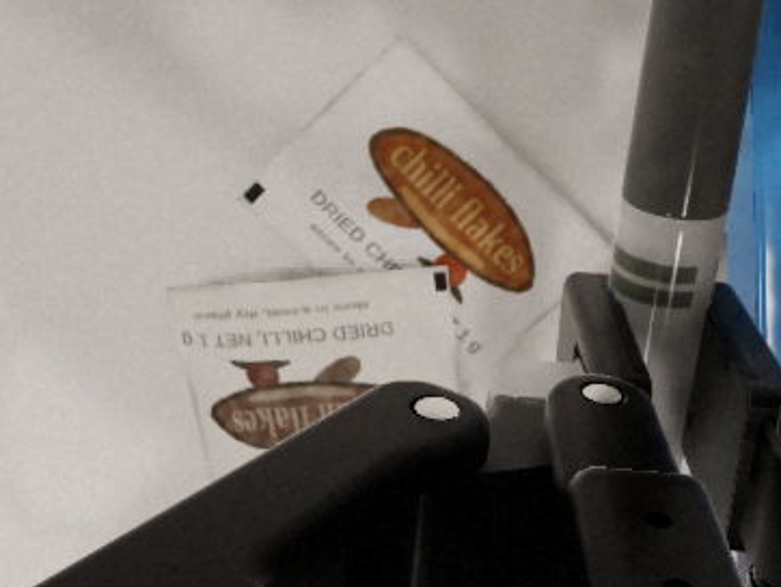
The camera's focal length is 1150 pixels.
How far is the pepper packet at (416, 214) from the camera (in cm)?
23.9
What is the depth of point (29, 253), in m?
0.23
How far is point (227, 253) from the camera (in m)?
0.23
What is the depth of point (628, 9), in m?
0.22
